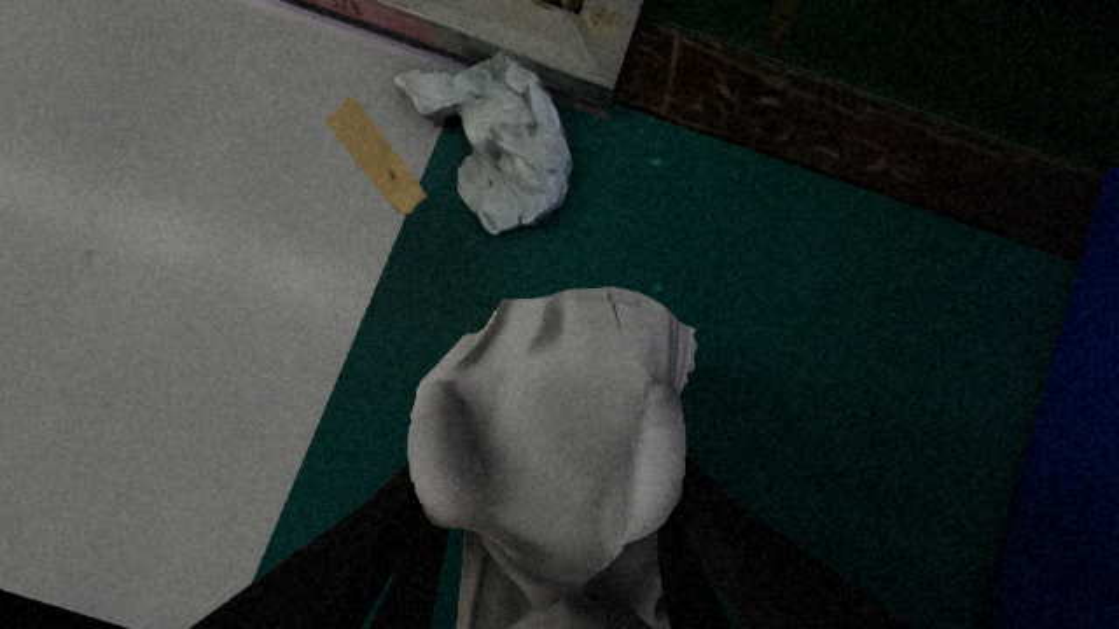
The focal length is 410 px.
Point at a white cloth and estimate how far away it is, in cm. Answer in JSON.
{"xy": [488, 437], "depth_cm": 8.7}
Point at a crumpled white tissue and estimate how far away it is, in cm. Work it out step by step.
Position in the image: (535, 168)
Edge pixels: (458, 73), (550, 212)
Size in the image = √((550 − 458)² + (212 − 73)²) = 167 px
True size ≈ 7.8 cm
Depth = focal length × true size / size in the image = 410 × 7.8 / 167 = 19.1 cm
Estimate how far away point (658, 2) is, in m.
0.236
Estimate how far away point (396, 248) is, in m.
0.201
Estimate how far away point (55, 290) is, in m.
0.192
